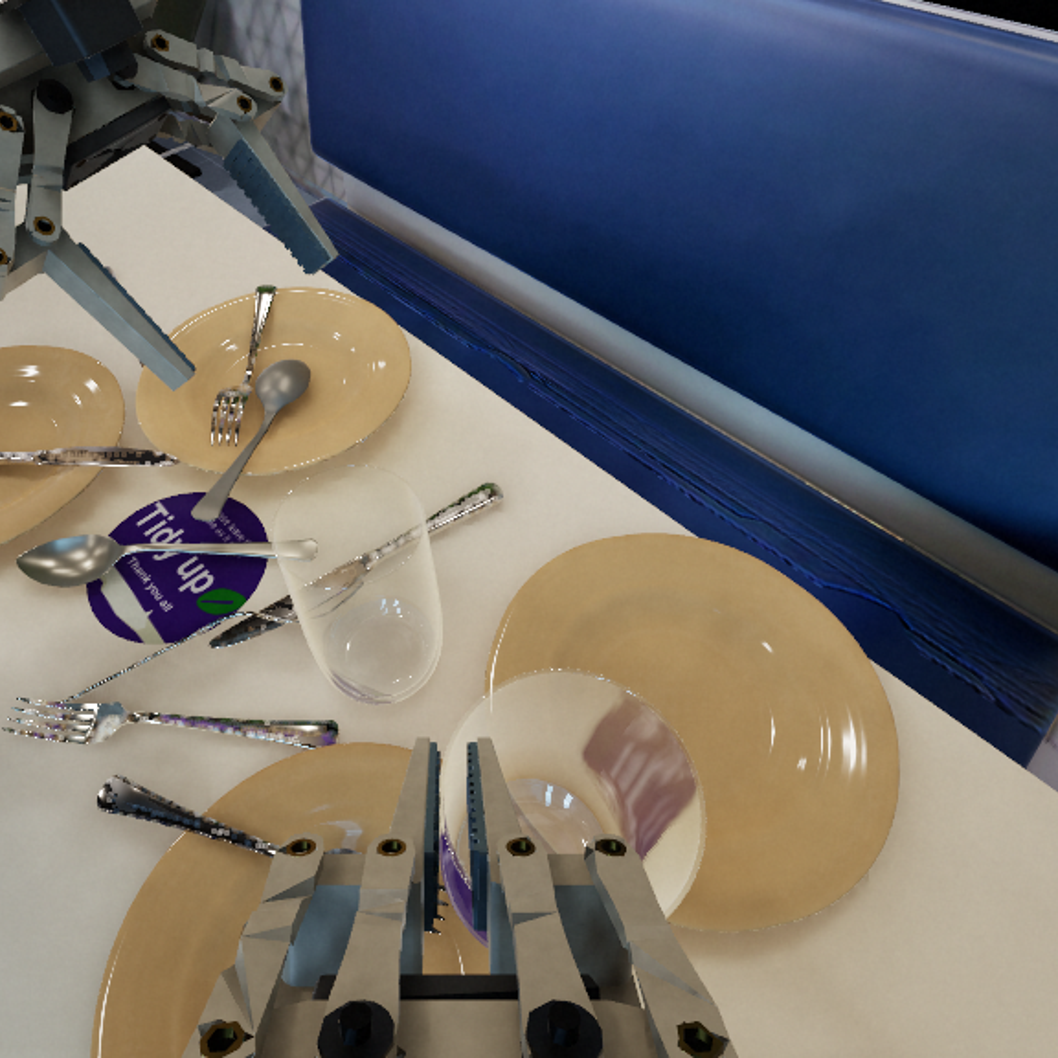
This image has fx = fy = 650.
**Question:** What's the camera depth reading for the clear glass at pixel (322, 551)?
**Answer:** In camera coordinates, the clear glass at pixel (322, 551) has a depth of 361 mm.

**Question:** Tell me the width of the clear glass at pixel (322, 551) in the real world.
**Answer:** The breadth of the clear glass at pixel (322, 551) is about 70 mm.

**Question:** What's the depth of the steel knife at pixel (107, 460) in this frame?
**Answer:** From where the picture was taken, the steel knife at pixel (107, 460) is about 485 mm away.

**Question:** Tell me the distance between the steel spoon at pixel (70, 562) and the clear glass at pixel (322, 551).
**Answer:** Measured in 3D, the distance from the steel spoon at pixel (70, 562) to the clear glass at pixel (322, 551) is 219 mm.

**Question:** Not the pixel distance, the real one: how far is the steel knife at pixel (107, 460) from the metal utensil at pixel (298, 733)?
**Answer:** The segment joining the steel knife at pixel (107, 460) and the metal utensil at pixel (298, 733) has a length of 259 mm.

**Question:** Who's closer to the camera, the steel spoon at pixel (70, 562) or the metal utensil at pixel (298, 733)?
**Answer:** Of the steel spoon at pixel (70, 562) and the metal utensil at pixel (298, 733), the camera is closer to the metal utensil.

